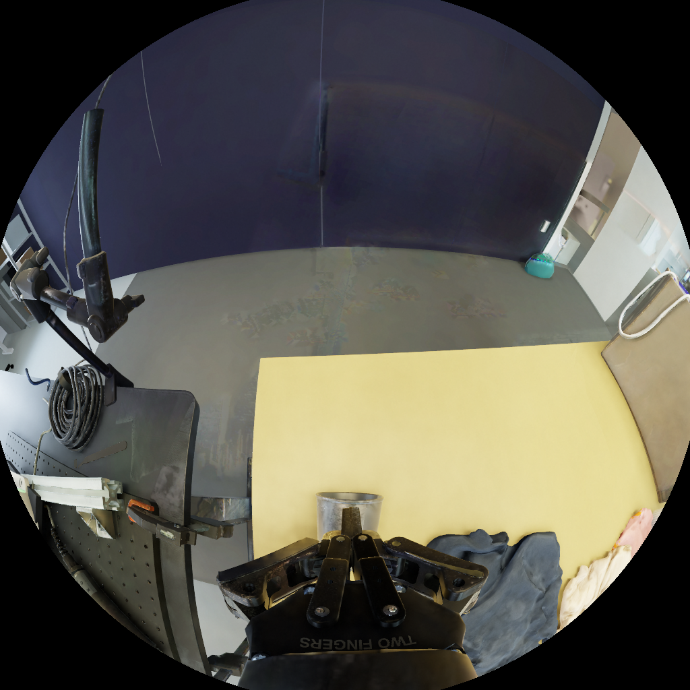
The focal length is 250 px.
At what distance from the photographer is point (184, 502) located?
208 millimetres

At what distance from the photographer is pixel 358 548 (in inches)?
3.86

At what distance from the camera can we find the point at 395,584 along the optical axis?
0.07 metres

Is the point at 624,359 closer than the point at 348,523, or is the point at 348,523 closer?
the point at 348,523

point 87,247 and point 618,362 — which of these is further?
point 618,362

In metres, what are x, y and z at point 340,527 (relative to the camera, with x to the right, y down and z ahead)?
(-0.004, 0.150, 0.164)

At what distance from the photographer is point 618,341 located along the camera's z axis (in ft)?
0.98

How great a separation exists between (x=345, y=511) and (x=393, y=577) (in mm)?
60

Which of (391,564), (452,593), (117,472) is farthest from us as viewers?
(117,472)

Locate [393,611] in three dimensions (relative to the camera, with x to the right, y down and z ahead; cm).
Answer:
(1.8, 9.7, 5.0)

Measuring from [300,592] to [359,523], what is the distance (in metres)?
0.07

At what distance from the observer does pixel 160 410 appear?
0.27 meters

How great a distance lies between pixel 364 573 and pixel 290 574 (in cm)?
5.1

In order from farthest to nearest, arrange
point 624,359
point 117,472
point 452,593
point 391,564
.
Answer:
point 624,359
point 117,472
point 391,564
point 452,593

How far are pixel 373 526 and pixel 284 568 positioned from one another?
0.11 m

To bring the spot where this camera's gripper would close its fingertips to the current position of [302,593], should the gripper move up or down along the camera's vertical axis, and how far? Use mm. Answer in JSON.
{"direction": "up", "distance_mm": 20}

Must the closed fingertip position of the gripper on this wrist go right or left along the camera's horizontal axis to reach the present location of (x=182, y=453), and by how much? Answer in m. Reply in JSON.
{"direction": "left", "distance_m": 0.206}

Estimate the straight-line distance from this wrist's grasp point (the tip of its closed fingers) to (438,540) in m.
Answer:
0.13

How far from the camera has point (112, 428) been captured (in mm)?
240

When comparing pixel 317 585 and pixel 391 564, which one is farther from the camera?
pixel 391 564

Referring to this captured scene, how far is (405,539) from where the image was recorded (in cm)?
10.4

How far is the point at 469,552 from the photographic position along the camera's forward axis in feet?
0.57

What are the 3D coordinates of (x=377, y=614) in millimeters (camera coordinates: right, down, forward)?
(12, 98, 50)

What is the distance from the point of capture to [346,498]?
226 mm

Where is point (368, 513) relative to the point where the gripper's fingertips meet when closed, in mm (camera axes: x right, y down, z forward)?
(16, 14, 22)

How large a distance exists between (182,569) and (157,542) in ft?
0.15

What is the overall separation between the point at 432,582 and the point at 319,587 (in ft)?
0.21
